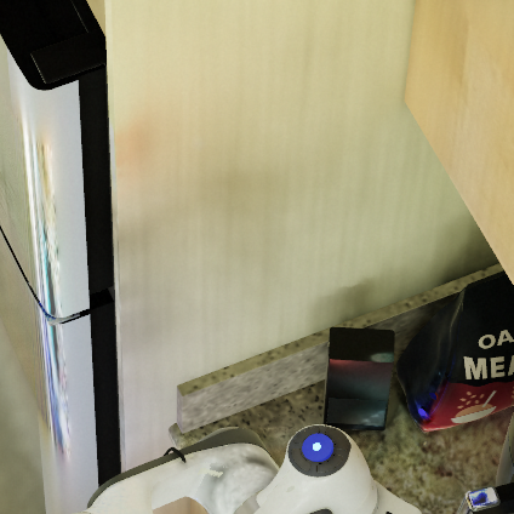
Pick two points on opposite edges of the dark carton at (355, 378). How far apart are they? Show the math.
True size ≈ 8.6 cm
Opposite edges: (326, 376), (391, 381)
Size in pixels = √((391 - 326)² + (381 - 376)²) = 65 px
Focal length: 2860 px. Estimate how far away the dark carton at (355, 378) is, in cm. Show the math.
Depth = focal length × true size / size in pixels = 2860 × 8.6 / 65 = 378.4 cm
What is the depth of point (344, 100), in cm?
342.3
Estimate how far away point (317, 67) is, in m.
3.340
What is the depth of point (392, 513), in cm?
330.7
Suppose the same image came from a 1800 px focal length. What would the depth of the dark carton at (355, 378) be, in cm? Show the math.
Depth = focal length × true size / size in pixels = 1800 × 8.6 / 65 = 238.2 cm
